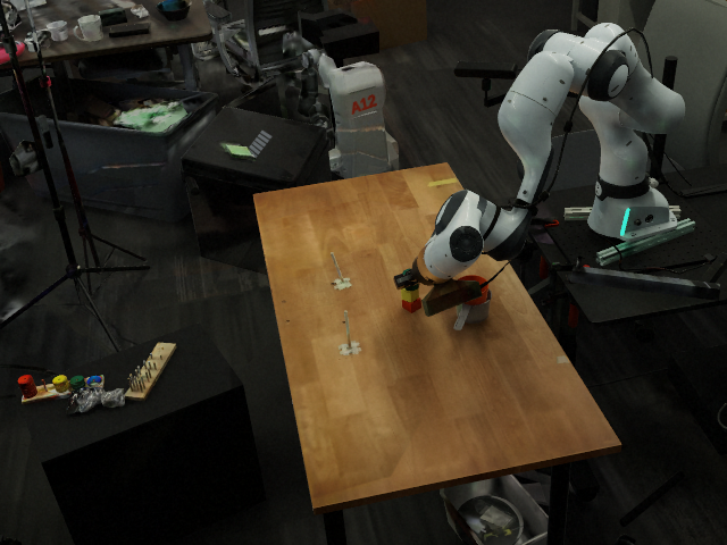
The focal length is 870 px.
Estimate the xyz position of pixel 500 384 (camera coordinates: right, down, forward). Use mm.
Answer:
(289, 236, 1836)

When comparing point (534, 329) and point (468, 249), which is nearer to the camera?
point (468, 249)

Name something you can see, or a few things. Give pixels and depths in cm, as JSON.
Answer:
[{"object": "grey pot", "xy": [465, 312], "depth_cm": 194.8}, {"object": "stacking board", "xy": [49, 392], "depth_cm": 226.5}, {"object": "wooden pegboard", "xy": [155, 360], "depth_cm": 234.0}, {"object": "crumpled clear bag", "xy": [89, 400], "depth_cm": 220.8}]

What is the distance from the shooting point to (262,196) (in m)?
2.558

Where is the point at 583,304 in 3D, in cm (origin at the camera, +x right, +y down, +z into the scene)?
(52.2, 7.7, 206.7)

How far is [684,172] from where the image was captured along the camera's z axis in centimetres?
255.3

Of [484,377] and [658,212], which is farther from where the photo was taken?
[658,212]

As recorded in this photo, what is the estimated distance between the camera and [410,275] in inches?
75.48

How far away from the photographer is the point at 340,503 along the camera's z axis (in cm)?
160.9

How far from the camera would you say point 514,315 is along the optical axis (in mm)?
2022

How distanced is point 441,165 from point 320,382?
0.999m

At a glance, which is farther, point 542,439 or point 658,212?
point 658,212

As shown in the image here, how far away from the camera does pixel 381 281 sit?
2.171 metres

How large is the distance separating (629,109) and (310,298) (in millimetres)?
868

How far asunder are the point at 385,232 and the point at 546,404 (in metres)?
0.759

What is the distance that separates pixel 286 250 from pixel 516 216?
74.9cm

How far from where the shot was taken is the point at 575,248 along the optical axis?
224.8 centimetres

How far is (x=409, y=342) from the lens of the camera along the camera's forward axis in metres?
1.969
